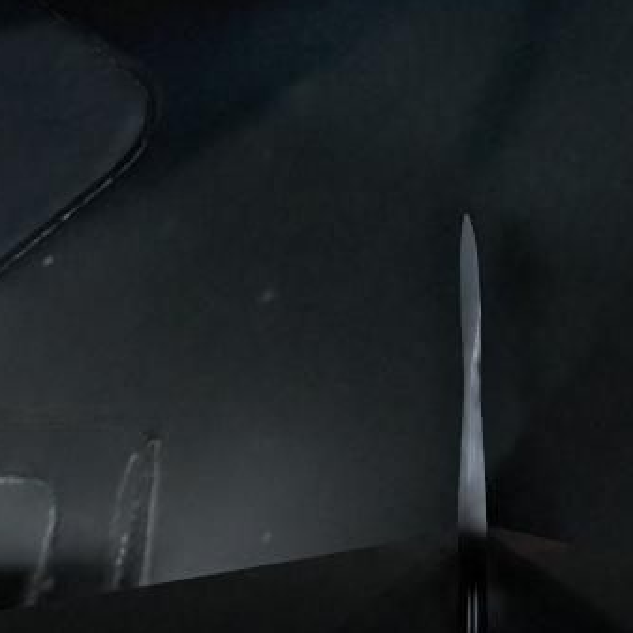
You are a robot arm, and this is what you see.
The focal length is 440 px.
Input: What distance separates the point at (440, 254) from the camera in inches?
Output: 3.7 inches
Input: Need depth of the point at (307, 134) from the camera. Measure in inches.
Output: 4.4 inches
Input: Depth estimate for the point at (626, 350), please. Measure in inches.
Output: 3.0 inches
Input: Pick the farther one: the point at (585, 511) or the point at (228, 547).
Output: the point at (228, 547)
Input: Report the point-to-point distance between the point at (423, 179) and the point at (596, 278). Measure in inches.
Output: 1.8 inches
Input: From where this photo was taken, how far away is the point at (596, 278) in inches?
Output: 3.2 inches
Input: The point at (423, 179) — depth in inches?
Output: 3.9 inches
